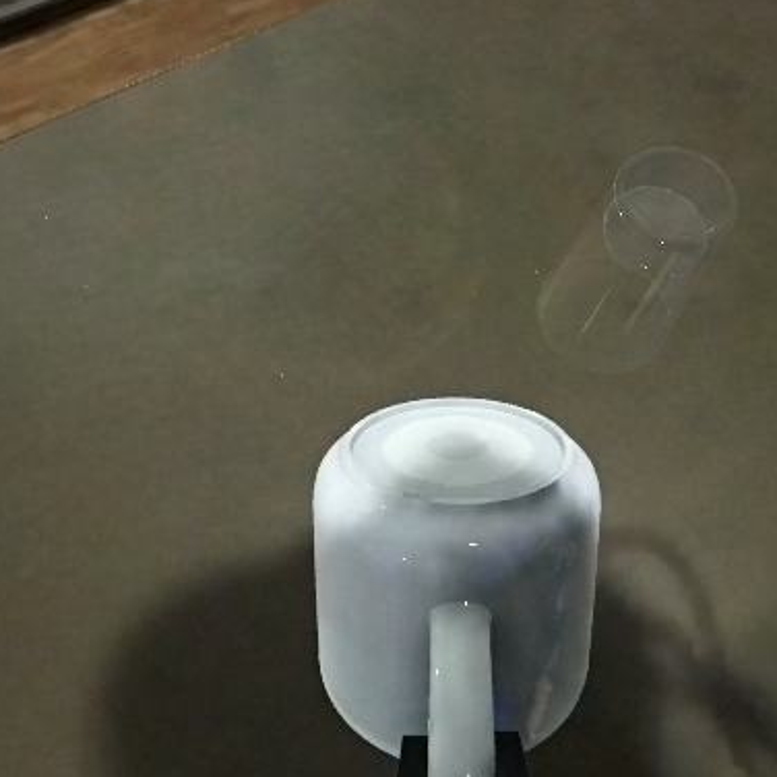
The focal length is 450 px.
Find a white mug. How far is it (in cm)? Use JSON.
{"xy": [499, 643], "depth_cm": 10.3}
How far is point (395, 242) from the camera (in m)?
0.267
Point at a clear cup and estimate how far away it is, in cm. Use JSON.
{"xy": [656, 211], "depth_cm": 17.7}
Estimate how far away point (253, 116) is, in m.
0.288
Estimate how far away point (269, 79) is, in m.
0.296
